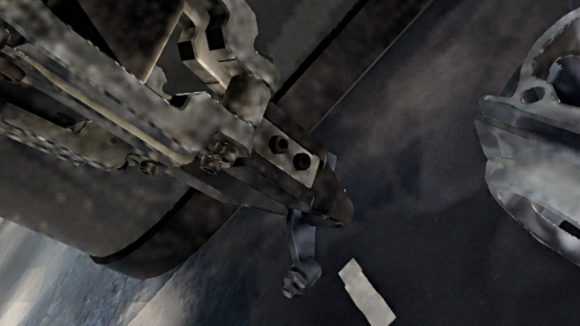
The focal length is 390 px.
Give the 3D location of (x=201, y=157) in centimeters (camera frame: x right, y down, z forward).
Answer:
(-2.3, -0.1, 10.4)

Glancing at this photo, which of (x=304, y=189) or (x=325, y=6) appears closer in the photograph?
(x=304, y=189)

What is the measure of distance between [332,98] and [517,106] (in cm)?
18.6

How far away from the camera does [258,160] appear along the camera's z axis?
105 millimetres

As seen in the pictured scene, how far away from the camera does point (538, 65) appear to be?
17.1 centimetres

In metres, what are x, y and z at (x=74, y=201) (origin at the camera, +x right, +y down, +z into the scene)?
(-0.167, 0.031, 0.318)

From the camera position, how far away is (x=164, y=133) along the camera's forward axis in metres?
0.075

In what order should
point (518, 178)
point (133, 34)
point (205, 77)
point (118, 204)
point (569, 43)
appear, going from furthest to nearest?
1. point (118, 204)
2. point (569, 43)
3. point (518, 178)
4. point (205, 77)
5. point (133, 34)

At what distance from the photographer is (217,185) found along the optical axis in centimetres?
13.6

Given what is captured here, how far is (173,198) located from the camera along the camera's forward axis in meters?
0.333

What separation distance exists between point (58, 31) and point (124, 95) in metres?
0.013

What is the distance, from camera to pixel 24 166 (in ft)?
0.966

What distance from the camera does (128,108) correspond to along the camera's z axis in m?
0.069

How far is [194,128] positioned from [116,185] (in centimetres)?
26.4

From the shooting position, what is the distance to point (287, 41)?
307 millimetres

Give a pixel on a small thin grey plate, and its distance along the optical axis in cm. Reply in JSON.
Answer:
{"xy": [349, 275], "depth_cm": 28.8}

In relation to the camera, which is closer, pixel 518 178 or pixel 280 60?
pixel 518 178

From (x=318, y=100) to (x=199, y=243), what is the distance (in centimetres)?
16.6
